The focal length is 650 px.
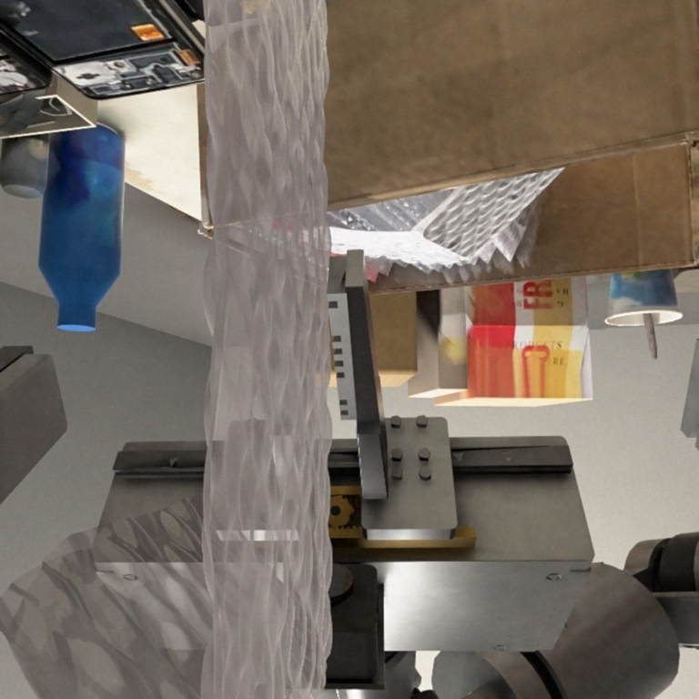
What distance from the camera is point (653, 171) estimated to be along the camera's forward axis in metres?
0.454

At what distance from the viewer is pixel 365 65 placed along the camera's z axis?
0.317 metres

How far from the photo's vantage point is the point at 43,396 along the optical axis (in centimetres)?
7.7

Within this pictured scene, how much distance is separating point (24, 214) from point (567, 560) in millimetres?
617

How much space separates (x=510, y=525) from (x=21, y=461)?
0.148 metres

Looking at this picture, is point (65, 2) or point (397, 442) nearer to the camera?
point (397, 442)

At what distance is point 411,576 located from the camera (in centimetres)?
19.0

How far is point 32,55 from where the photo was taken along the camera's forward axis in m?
0.294

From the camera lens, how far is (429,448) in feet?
0.629

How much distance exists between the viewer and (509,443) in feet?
0.681

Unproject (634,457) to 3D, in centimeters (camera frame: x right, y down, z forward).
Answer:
(55.4, 20.9, 125.4)

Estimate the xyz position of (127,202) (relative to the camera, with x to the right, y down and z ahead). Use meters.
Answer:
(-0.206, -0.136, 0.600)

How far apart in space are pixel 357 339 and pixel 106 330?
1.089 metres

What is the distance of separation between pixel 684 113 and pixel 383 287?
0.986 ft

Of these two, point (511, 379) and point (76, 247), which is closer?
point (76, 247)

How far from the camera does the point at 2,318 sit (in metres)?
0.914

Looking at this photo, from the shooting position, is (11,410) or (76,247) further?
(76,247)

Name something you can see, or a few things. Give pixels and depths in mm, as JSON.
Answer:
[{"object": "blue bottle", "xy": [75, 217], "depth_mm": 423}]
